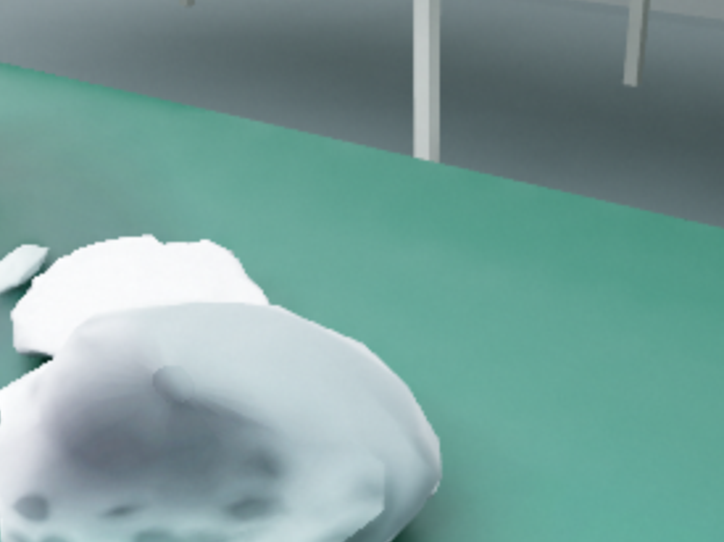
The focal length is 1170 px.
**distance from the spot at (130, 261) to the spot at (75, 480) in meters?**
around 0.189 m

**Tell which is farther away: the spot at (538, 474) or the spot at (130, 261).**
the spot at (130, 261)

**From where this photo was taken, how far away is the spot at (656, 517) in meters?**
around 0.443 m

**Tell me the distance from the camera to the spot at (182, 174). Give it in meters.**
around 0.778 m

